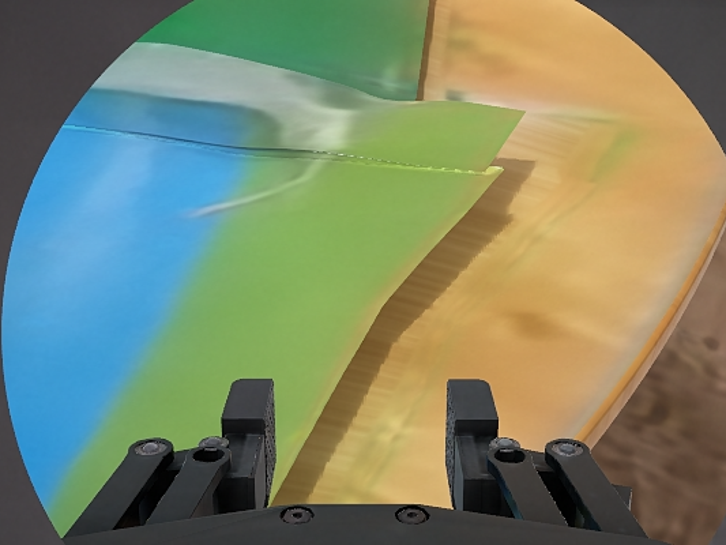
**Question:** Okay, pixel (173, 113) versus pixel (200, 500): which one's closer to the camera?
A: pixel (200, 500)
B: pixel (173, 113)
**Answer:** A: pixel (200, 500)

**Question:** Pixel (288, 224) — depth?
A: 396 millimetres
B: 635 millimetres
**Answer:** A: 396 millimetres

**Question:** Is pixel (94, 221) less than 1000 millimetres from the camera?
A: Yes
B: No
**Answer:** A: Yes

